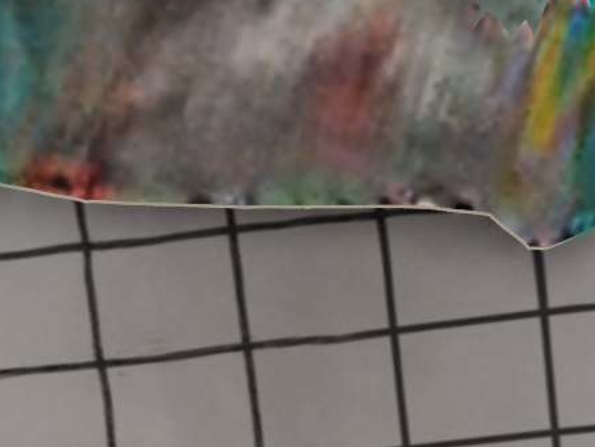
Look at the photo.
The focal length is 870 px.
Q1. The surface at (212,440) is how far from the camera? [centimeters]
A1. 28.7 centimetres

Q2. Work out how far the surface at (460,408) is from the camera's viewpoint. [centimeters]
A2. 28.7 centimetres

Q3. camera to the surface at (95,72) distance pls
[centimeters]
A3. 24.3 centimetres

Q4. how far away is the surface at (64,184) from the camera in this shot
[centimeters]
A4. 25.3 centimetres

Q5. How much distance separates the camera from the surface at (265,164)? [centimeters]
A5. 25.0 centimetres

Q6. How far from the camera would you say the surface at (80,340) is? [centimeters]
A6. 28.3 centimetres

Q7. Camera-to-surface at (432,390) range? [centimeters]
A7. 28.6 centimetres

